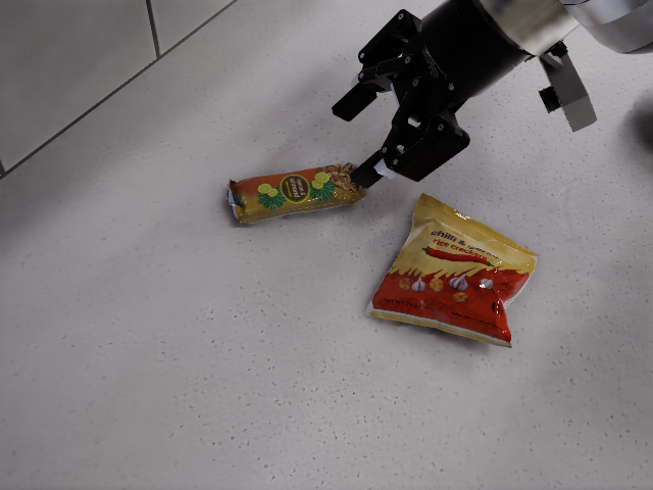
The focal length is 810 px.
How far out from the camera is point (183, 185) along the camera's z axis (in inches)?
29.67

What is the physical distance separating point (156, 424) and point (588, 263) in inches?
15.51

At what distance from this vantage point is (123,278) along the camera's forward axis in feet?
2.282

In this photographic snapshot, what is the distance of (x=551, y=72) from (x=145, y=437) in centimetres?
42.2

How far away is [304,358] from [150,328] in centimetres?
13.0

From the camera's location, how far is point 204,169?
2.508ft

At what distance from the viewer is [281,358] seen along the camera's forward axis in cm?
65.7

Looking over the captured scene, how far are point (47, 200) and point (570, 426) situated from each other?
0.493 meters

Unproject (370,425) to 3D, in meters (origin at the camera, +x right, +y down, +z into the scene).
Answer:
(0.034, 0.140, 0.628)

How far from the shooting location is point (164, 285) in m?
0.693

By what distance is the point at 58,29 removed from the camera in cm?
70.6

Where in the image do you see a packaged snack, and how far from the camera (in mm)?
(271, 199), 718 mm

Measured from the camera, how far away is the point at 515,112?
81.7 centimetres

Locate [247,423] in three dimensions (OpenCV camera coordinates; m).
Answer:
(-0.061, 0.138, 0.626)

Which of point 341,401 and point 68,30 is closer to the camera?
point 341,401

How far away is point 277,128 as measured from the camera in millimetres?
796

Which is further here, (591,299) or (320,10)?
(320,10)

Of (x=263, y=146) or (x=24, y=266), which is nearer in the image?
(x=24, y=266)
